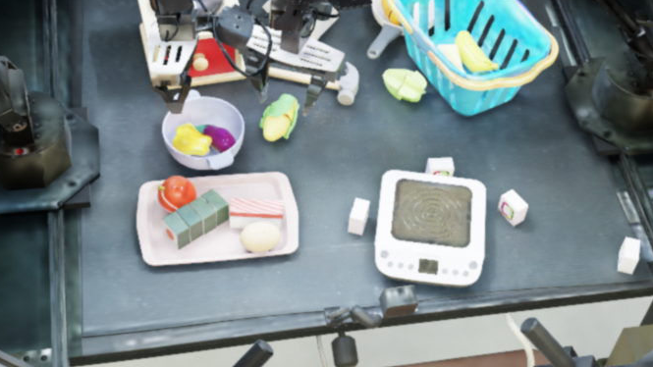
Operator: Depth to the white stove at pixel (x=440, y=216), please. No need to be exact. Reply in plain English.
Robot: The white stove at pixel (x=440, y=216) sits about 159cm away.
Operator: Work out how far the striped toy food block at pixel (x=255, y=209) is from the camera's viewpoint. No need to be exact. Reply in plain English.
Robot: Estimated at 158cm.
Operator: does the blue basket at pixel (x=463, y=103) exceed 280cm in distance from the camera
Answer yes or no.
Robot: no
